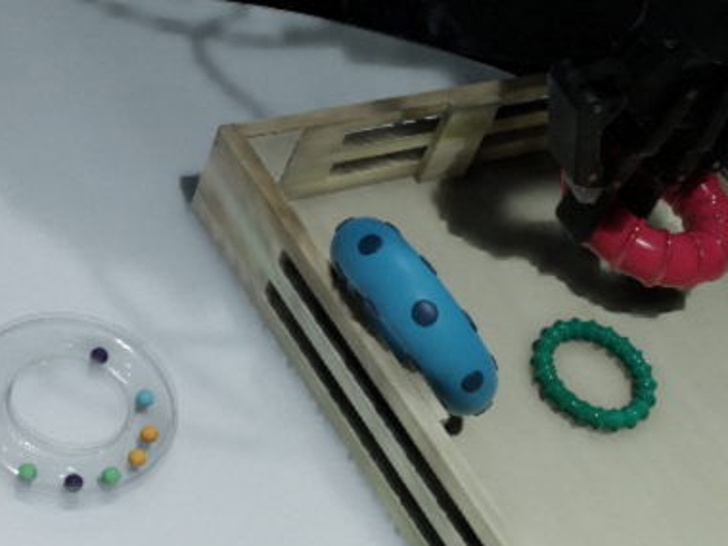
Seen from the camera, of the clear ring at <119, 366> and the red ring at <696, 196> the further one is the red ring.
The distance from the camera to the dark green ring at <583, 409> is 26.8 inches.
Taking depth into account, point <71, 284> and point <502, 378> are 7.6 inches apart.
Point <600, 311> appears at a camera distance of 29.4 inches.
